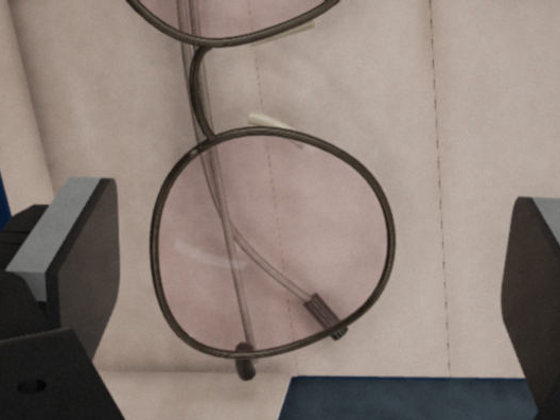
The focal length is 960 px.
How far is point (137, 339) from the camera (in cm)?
24.1
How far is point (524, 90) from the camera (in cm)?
19.5
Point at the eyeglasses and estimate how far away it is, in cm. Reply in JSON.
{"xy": [269, 214], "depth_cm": 19.3}
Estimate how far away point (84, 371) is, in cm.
8.8
